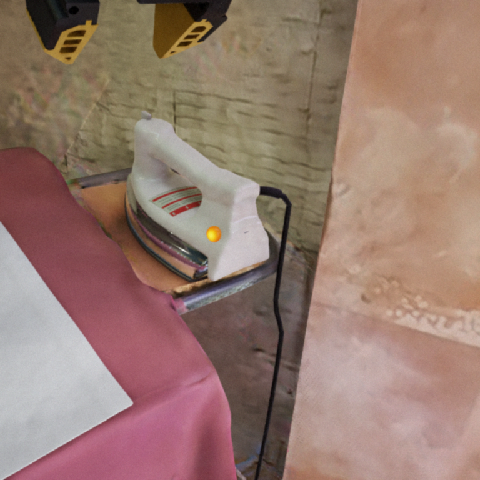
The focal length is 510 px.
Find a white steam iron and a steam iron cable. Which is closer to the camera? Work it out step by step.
White steam iron: at (160, 212), depth ~ 54.8 cm
Steam iron cable: at (270, 406), depth ~ 67.7 cm
Depths: 54.8 < 67.7
Answer: white steam iron
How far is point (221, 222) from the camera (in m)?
0.50
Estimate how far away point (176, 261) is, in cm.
53.2
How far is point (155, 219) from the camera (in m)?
0.55
